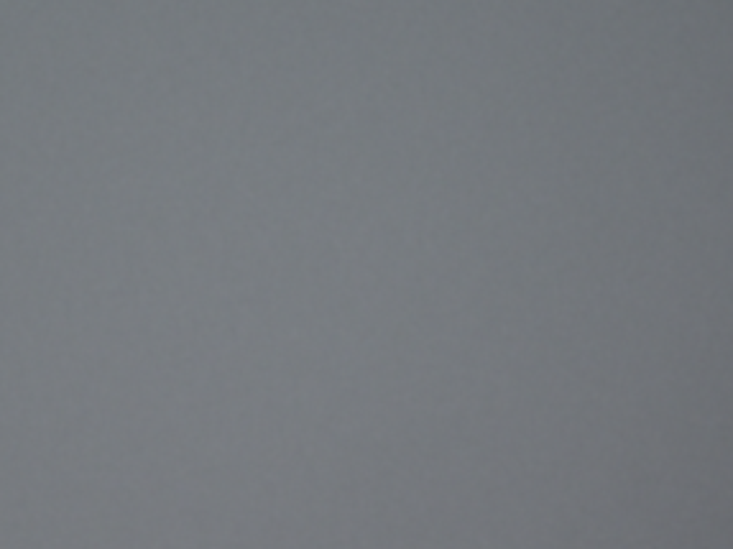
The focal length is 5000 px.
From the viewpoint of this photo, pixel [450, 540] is 82.3 cm away.
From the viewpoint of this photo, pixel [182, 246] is 81.0 cm away.
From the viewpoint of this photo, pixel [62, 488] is 78.8 cm away.
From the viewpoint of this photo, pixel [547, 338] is 84.3 cm away.
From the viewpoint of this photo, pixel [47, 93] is 80.4 cm away.
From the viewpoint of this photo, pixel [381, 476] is 81.9 cm away.
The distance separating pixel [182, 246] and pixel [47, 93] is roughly 3.3 cm.
